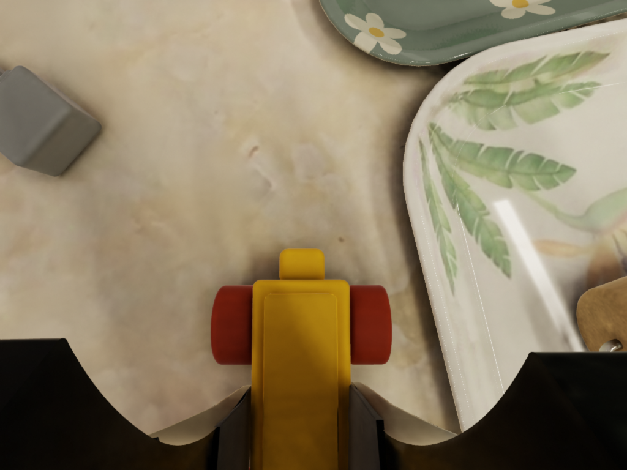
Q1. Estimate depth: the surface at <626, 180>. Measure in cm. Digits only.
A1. 16.3

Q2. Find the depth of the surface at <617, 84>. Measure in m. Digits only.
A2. 0.166

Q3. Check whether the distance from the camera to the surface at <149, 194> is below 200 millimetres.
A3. yes

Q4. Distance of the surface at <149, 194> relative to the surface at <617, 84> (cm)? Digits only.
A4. 21.0

